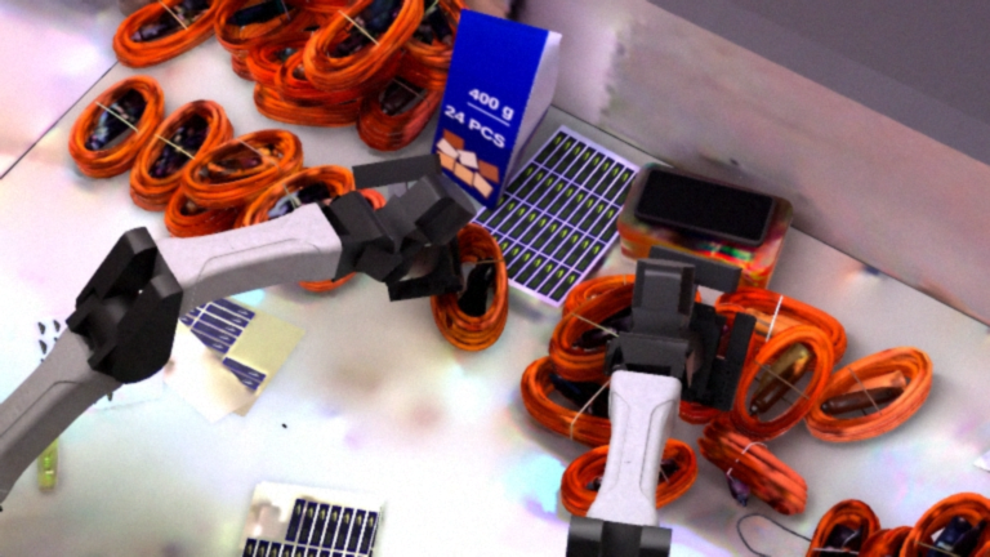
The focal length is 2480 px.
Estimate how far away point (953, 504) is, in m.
2.492
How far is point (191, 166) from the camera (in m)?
2.778
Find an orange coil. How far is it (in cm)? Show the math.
Position in the image: (244, 151)
Opposite edges: (187, 198), (300, 141)
Span in pixels = √((300 - 187)² + (198 - 141)²) = 127 px
Physical span ≈ 14.5 cm
Depth = focal length × physical span / span in pixels = 2480 × 14.5 / 127 = 283.1 cm
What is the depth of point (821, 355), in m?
2.635
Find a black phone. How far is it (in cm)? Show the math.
Position in the image: (739, 221)
Opposite edges: (640, 192), (769, 223)
Span in pixels = √((769 - 640)² + (223 - 192)²) = 133 px
Physical span ≈ 14.7 cm
Depth = focal length × physical span / span in pixels = 2480 × 14.7 / 133 = 274.1 cm
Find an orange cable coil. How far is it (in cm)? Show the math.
Position in the image: (487, 271)
Opposite edges: (453, 345), (496, 242)
Span in pixels = √((496 - 453)² + (345 - 242)²) = 112 px
Physical span ≈ 12.7 cm
Depth = focal length × physical span / span in pixels = 2480 × 12.7 / 112 = 281.2 cm
